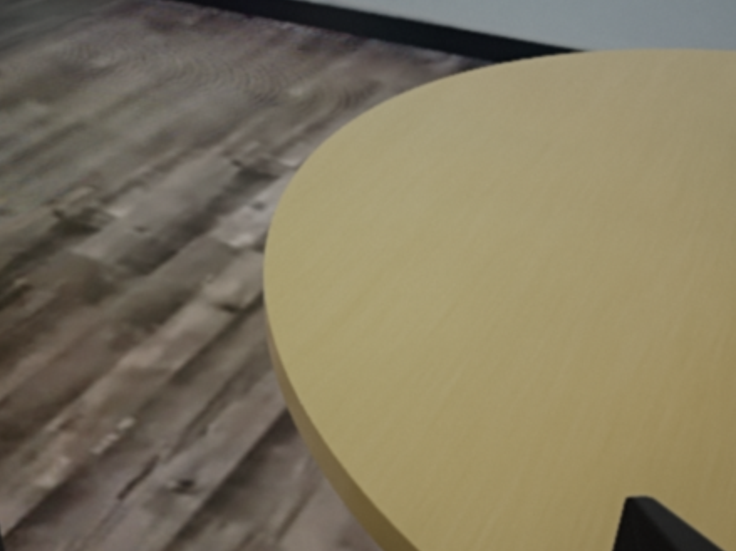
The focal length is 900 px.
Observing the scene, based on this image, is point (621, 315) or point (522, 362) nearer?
point (522, 362)

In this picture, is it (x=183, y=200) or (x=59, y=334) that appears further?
(x=183, y=200)

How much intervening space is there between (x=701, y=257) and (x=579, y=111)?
182 mm

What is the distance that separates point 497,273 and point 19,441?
109.2 centimetres

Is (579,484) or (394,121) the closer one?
(579,484)

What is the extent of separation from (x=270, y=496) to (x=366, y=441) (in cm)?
96.1

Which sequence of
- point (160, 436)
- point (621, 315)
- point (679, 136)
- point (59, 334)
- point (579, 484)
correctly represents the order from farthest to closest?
point (59, 334) > point (160, 436) > point (679, 136) > point (621, 315) > point (579, 484)

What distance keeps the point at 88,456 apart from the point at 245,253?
59.3 centimetres

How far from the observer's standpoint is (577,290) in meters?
0.435

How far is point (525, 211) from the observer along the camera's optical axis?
1.629 ft

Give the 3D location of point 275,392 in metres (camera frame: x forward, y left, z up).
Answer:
(1.445, 0.148, -0.189)

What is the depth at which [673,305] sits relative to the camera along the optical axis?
0.427 m

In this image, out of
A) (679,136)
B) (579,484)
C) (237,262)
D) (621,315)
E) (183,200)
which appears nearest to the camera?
(579,484)

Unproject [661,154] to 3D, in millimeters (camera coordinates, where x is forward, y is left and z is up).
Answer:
(561, -179, 74)

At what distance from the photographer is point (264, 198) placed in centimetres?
197.7

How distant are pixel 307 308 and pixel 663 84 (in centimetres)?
37.2

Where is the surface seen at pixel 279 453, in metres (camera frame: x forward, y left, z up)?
(1.334, 0.132, -0.264)

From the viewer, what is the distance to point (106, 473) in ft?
4.218

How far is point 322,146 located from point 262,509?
0.804 meters

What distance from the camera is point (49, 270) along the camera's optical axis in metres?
1.714

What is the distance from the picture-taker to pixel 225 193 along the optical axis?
199.1cm

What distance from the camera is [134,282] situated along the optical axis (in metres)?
1.691

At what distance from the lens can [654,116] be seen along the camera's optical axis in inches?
23.99
